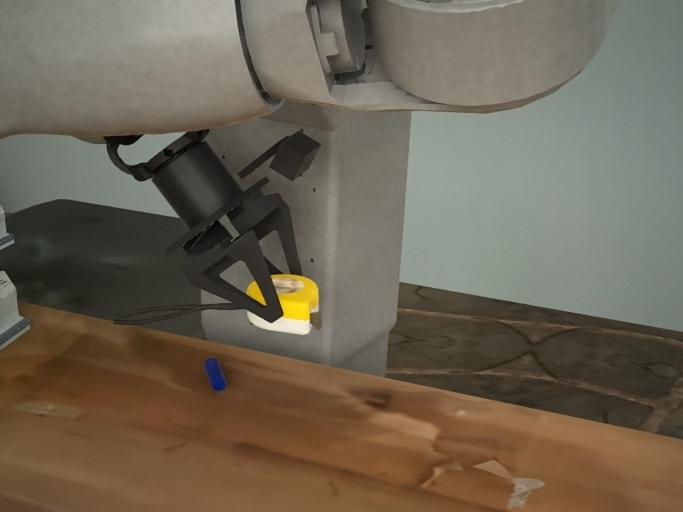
the point at (174,55) depth (from camera):
40.7cm
measured distance the point at (132,138) to the blue pen cap @ (219,381):
23.1cm
farther target (the point at (248,38), the blue pen cap @ (219,381)):
The blue pen cap @ (219,381)
camera-nearest of the point at (123,105) and the point at (197,152):
The point at (123,105)
camera depth of the point at (132,138):
70.6cm
straight-line distance the point at (225,234) to the point at (197,152):
8.0cm
true distance the point at (174,55) to the point at (248,38):
3.7cm
